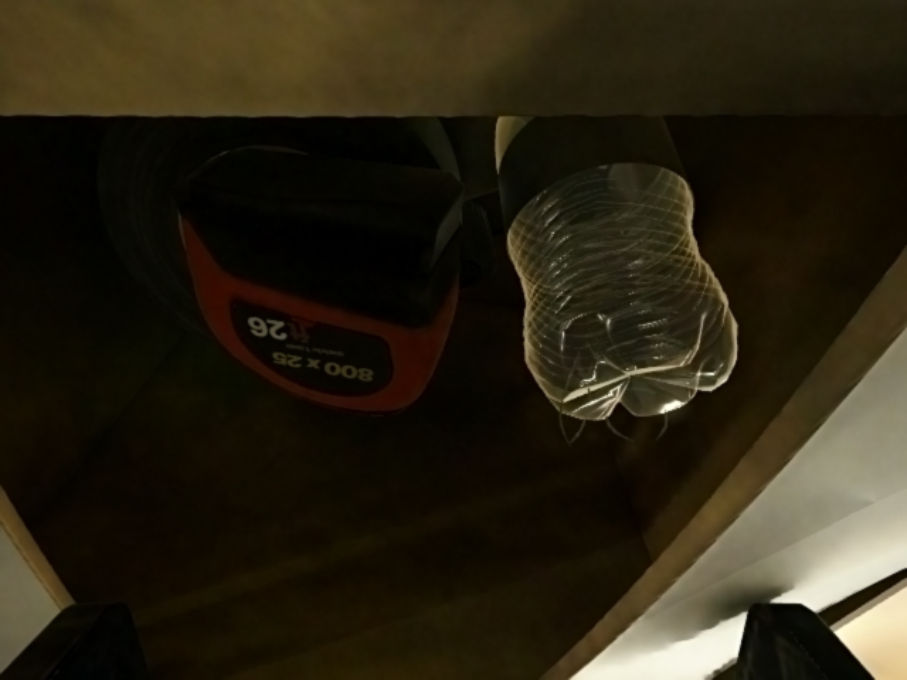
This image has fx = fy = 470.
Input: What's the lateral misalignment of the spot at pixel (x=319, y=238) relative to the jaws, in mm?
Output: 33 millimetres left, approximately.
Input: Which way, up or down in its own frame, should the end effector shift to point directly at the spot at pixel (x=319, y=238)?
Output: Shift up.
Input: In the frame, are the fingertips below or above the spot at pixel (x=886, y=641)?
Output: In the frame, the fingertips are above the spot at pixel (x=886, y=641).
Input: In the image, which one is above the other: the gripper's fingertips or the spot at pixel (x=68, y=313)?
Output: In the image, the spot at pixel (x=68, y=313) is above the gripper's fingertips.
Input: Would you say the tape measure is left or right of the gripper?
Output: That's left.
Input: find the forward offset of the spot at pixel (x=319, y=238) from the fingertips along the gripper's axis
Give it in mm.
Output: That'd be 61 millimetres.
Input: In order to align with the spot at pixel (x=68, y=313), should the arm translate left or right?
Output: Hmm, left.
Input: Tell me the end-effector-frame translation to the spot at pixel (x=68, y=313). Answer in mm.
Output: It's 143 millimetres left, 18 millimetres up and 107 millimetres forward.
